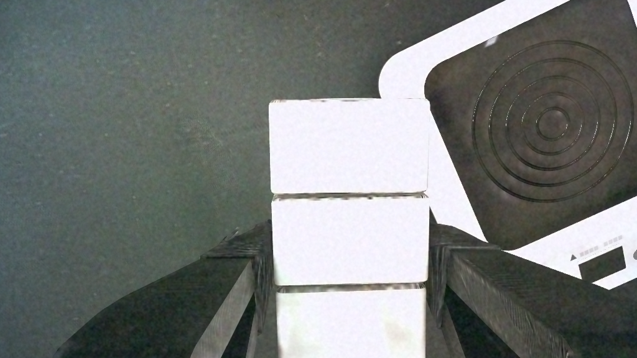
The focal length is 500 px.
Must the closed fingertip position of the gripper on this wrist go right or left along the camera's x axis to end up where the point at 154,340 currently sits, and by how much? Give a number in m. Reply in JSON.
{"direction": "left", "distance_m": 0.031}

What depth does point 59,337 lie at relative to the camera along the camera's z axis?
1.071 ft

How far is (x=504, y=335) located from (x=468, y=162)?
0.627 ft

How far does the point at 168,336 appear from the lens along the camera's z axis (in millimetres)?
75

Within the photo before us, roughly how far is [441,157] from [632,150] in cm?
10.4

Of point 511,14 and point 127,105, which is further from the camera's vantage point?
point 127,105

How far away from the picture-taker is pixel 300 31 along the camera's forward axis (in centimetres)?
28.9

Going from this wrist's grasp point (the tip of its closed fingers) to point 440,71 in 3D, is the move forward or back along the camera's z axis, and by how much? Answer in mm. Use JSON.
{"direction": "forward", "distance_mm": 114}

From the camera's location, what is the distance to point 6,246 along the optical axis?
1.028 ft

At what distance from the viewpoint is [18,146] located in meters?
0.301

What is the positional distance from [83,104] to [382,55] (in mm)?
179

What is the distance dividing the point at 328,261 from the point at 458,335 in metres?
0.034

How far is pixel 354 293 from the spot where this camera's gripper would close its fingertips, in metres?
0.031

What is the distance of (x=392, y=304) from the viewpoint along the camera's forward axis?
0.393 ft

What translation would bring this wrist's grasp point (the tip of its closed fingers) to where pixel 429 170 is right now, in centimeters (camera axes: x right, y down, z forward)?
(5.3, -1.9, 12.5)

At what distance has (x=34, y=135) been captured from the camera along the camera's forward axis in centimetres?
30.0

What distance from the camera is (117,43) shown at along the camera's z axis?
0.950 feet

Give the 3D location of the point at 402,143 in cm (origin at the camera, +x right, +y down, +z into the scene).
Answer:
(1.9, -0.8, 11.4)

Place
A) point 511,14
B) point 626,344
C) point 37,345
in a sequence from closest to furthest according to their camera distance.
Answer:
point 626,344
point 511,14
point 37,345

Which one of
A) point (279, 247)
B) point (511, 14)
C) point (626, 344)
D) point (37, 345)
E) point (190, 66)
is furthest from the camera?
point (37, 345)

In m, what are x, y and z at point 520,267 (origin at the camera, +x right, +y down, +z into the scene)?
(0.041, 0.018, 0.102)

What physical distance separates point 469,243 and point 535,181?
0.578 ft

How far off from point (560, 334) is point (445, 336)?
5.4 centimetres

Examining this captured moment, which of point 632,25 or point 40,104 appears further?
point 40,104

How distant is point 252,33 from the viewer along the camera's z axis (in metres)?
0.289

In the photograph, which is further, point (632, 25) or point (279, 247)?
point (632, 25)

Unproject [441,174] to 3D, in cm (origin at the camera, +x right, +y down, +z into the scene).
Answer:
(6.7, -0.2, 27.3)
